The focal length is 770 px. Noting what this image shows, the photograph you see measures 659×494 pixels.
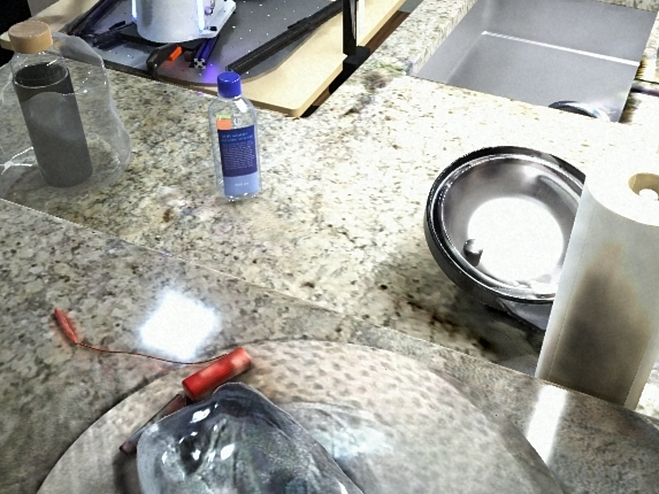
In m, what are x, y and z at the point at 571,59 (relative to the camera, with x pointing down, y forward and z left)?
(-0.440, 1.773, -0.565)

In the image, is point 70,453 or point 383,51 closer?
point 70,453

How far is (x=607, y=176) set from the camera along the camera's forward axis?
25.56 inches

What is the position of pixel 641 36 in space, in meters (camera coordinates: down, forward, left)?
(-0.478, 1.709, -0.706)

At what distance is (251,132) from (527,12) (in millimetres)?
1044

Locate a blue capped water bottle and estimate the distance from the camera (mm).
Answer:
(228,161), 1039 mm

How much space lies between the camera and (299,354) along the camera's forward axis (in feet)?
2.349

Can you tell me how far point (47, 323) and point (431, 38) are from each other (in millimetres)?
986

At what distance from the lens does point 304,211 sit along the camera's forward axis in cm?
107.2

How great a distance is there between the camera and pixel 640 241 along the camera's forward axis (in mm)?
613

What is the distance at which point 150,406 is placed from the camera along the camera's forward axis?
2.209 ft

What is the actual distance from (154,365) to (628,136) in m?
0.863

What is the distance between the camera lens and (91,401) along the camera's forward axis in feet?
2.245

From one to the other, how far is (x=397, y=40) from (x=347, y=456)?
101.9cm

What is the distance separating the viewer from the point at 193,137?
3.987 ft

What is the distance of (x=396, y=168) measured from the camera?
1.150 m

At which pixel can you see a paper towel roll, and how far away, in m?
(608, 286), 0.654 m

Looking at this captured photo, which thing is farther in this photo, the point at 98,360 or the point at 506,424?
the point at 98,360

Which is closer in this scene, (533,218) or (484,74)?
(533,218)
